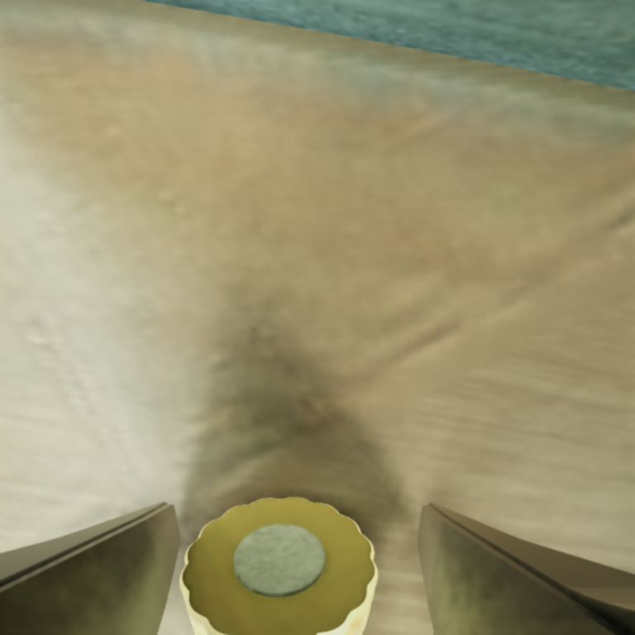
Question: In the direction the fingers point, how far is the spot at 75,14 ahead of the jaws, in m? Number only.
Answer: 0.057

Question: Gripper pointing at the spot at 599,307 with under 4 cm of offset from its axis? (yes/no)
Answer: no

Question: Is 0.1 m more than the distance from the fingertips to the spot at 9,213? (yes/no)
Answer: yes

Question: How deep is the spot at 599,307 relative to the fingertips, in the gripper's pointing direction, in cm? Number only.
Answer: 2.9

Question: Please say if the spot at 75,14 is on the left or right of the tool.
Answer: left

